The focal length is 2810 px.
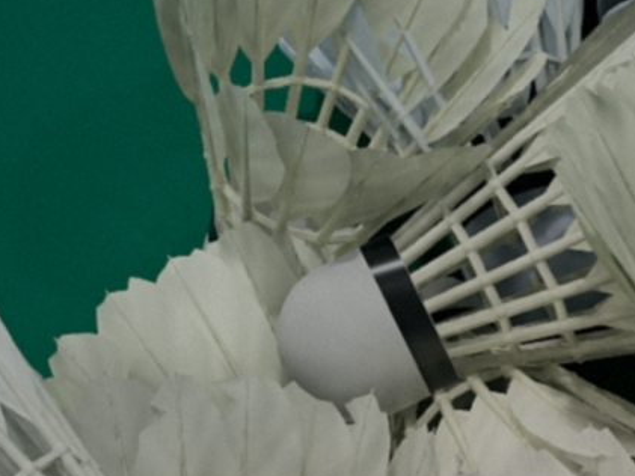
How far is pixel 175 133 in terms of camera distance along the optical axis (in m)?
0.55

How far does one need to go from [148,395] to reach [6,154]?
0.14 meters

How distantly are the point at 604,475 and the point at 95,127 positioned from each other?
7.33 inches

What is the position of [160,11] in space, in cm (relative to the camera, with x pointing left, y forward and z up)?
(2.5, 44.6, 3.6)

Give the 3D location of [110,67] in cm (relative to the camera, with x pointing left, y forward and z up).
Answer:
(4.1, 56.2, 3.4)

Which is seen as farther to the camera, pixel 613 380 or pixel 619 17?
pixel 613 380

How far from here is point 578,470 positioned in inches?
15.82

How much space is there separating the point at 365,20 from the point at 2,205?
0.11 m

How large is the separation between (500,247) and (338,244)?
0.04 metres

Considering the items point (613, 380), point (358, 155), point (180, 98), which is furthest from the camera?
point (180, 98)

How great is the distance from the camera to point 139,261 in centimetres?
53.3

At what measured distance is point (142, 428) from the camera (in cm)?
43.5

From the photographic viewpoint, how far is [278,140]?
436 mm

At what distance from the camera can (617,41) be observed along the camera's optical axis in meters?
0.45

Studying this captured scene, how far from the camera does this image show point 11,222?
554mm

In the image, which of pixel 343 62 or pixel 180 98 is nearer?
pixel 343 62

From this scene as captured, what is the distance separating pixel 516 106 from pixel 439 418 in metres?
0.05

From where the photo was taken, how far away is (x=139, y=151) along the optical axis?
54.7cm

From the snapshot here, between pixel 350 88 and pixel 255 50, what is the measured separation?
0.04 metres

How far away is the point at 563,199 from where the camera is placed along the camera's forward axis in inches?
16.83

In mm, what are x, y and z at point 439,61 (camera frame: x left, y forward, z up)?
(-21, 471, 30)

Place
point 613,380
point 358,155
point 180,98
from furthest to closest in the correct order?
point 180,98 → point 613,380 → point 358,155
